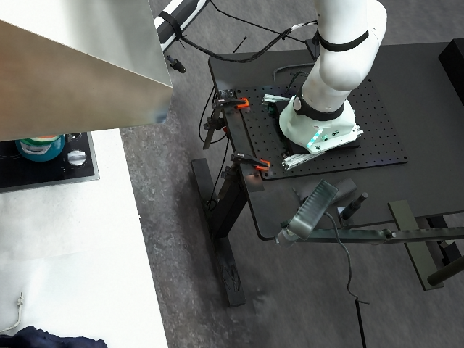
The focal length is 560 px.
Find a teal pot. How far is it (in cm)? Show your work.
Position in the image: (38, 151)
Endpoints: (18, 151), (63, 146)
Span in the image = √((63 − 18)² + (151 − 146)²) = 45 px
Real span ≈ 9.8 cm
Depth = focal length × real span / span in the image = 560 × 9.8 / 45 = 122.0 cm
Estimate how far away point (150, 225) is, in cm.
219.6
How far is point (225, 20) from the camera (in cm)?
280.7
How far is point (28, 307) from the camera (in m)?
1.105
